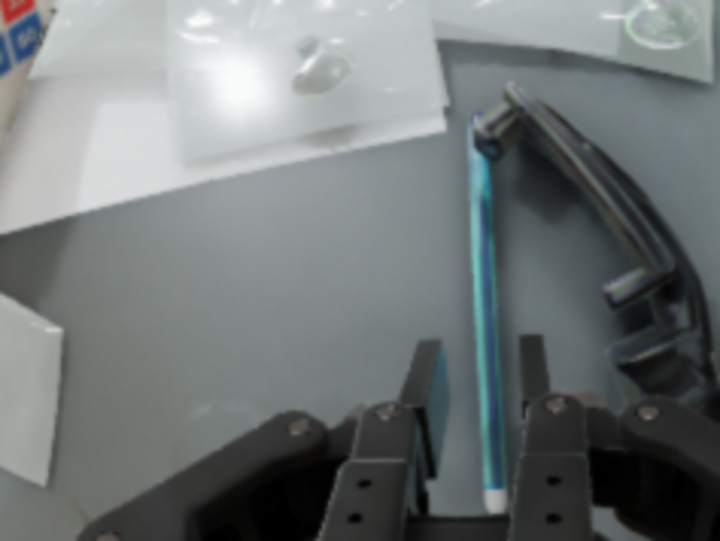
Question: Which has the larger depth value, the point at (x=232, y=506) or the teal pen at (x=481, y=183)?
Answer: The teal pen at (x=481, y=183)

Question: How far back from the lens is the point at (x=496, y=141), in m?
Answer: 0.181 m

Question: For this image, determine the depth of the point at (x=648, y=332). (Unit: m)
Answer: 0.168 m

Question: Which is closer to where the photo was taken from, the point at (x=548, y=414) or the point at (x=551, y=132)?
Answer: The point at (x=548, y=414)

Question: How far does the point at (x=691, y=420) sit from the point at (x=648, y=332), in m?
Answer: 0.076 m

